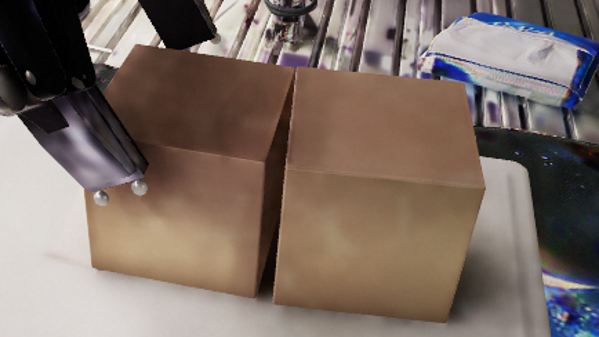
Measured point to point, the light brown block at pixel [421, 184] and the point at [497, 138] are 493 mm apart.
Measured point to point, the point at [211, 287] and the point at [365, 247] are 57 mm apart.
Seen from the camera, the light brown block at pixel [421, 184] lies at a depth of 236 mm.
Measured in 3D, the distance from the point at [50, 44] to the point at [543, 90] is 630 mm.
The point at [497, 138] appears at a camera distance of 709 mm.
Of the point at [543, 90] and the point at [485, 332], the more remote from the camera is the point at [543, 90].
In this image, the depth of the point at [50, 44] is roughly 196 mm.
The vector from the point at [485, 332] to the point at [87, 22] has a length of 665 mm.
